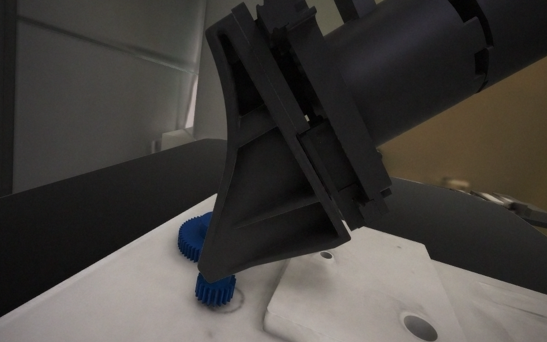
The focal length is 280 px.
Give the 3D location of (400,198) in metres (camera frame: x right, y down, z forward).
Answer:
(0.209, 0.045, 0.459)

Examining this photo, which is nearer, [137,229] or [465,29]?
[465,29]

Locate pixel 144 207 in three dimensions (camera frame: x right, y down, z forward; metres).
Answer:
(-0.125, 0.035, 0.271)

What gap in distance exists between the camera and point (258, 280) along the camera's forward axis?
0.618 feet

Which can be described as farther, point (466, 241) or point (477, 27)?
point (466, 241)

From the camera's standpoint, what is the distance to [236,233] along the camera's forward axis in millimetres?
139

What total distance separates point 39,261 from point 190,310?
107mm

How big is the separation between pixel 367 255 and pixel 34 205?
28.0cm

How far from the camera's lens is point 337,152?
11.4 centimetres

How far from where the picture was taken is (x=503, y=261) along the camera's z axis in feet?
0.992

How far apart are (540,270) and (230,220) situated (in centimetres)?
35.4

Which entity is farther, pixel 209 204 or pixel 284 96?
pixel 209 204

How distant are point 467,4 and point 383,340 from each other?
153 mm

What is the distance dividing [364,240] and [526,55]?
0.172 meters

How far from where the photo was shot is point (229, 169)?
11.9 cm

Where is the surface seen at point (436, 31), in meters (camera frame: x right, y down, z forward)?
(0.059, -0.051, 0.102)

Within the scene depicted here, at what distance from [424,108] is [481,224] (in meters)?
0.396

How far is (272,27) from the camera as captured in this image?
86mm

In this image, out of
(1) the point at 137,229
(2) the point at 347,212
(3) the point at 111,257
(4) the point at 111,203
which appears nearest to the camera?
(2) the point at 347,212

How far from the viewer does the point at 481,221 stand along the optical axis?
42.2cm

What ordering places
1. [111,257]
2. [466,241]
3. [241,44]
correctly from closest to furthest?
[241,44] → [111,257] → [466,241]

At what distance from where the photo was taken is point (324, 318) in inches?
5.83

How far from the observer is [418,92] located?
0.107m
